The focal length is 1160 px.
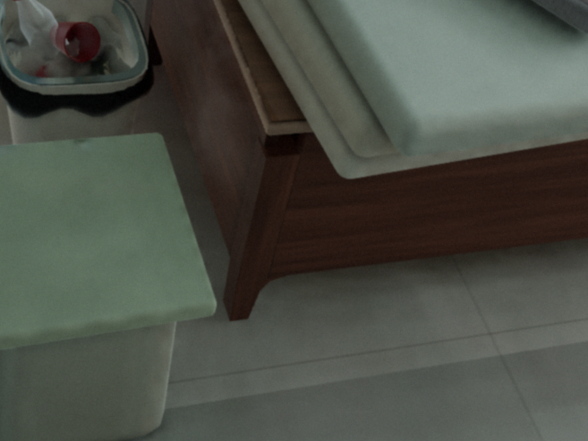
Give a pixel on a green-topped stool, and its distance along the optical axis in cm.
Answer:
(6,292), 141.5 cm

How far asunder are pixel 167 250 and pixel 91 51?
50.7 cm

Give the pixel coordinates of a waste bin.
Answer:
[94,64]

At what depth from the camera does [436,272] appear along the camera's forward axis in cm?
204.5

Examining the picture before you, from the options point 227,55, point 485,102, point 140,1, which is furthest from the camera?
point 140,1

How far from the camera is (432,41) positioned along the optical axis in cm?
142.2

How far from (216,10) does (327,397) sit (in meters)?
0.62

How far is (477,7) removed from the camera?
4.876 ft

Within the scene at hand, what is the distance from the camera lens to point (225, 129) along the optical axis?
1785 millimetres

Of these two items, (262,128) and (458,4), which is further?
(262,128)

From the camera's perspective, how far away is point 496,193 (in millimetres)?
1836

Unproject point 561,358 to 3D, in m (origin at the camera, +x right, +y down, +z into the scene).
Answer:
(0.456, 0.235, 1.967)

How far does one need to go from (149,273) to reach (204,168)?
477mm

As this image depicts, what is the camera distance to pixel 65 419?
161.4cm

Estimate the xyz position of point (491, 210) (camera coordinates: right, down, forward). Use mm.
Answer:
(319, -16, 1868)

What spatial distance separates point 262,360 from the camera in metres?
1.85

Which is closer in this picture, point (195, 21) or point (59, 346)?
point (59, 346)

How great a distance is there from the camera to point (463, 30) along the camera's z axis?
1.45 meters

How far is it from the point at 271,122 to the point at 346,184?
21.6 centimetres
